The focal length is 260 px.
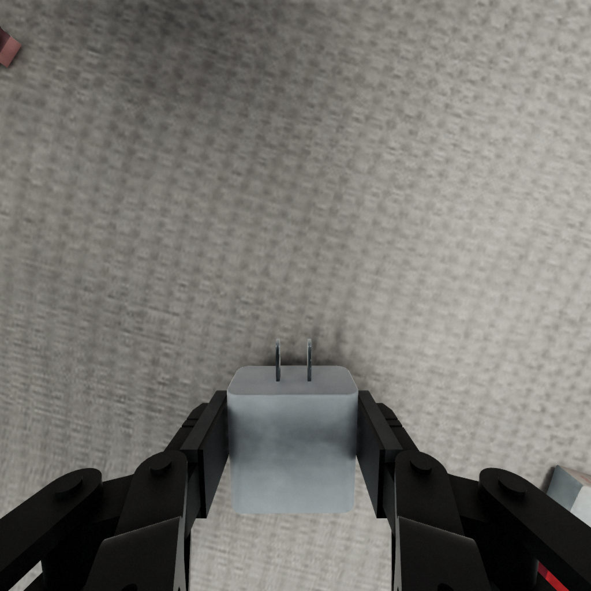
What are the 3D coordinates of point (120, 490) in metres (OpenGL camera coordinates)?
(-0.043, -0.048, -0.064)

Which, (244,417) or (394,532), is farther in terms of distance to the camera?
(244,417)

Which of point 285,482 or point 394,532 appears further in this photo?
point 285,482

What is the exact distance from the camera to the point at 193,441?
75 millimetres

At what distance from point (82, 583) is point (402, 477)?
0.075 m

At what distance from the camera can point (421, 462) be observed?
6.4 cm

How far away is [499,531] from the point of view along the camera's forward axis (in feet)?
0.181

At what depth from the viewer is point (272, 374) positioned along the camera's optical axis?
0.356ft

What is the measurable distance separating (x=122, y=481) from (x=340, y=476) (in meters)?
0.071

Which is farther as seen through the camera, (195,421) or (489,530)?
(195,421)

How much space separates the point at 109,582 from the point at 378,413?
7.7cm

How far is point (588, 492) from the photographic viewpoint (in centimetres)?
13.3

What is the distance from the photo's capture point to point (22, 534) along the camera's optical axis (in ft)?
0.160

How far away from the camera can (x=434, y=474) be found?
0.062 metres

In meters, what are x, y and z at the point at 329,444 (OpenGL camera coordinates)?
(0.013, -0.055, -0.094)

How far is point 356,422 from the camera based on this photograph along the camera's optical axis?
9.7 cm
